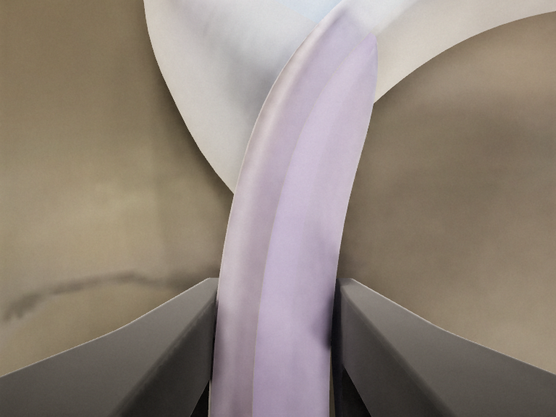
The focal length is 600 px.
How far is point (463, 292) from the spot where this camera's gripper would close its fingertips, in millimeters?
43

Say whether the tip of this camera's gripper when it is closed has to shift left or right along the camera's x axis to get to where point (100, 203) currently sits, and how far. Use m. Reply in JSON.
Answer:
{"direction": "left", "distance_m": 0.033}

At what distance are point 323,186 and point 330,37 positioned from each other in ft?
0.071

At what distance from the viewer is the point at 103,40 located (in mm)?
122

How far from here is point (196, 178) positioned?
11.6 cm

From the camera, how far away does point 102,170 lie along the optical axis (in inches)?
4.49

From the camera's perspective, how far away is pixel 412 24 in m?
0.095

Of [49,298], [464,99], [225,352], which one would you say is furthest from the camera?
[464,99]

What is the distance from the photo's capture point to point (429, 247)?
11.9 centimetres

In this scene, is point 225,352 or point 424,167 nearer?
point 225,352

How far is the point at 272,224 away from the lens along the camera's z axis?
0.078 meters

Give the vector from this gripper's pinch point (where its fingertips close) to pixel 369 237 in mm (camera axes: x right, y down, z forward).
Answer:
(18, -11, 23)

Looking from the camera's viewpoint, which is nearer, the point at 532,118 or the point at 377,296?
the point at 377,296

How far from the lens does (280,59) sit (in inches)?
3.52

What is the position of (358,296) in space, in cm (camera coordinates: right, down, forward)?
(1.0, 1.1, 7.5)

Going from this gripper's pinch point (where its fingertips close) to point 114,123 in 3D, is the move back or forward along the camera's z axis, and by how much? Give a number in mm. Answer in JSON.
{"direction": "forward", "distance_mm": 22}

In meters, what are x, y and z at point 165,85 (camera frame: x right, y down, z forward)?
(-0.023, -0.025, 0.121)

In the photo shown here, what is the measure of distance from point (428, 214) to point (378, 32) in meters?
0.046

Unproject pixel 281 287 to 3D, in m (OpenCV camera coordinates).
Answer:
(0.000, 0.010, 0.076)

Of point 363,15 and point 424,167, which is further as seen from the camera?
point 424,167

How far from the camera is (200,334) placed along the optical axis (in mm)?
65

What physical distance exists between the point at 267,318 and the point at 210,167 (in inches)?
1.94

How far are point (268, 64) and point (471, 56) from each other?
6.3 cm

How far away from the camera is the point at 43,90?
0.384 feet

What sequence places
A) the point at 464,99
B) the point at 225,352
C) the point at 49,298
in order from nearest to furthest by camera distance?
the point at 225,352, the point at 49,298, the point at 464,99

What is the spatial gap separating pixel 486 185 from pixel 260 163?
0.212 ft

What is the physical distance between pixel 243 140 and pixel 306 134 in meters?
0.014
